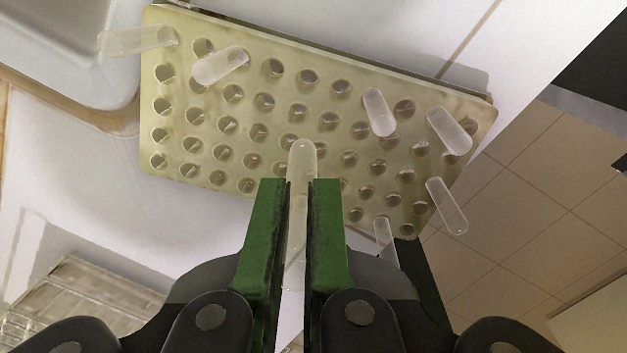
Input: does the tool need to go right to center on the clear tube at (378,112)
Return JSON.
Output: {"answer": true}
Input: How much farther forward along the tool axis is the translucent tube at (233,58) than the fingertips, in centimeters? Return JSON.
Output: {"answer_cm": 9.6}
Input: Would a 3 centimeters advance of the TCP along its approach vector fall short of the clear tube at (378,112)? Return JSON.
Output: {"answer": true}
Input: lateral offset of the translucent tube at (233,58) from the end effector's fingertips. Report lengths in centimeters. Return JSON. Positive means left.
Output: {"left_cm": 3.7}
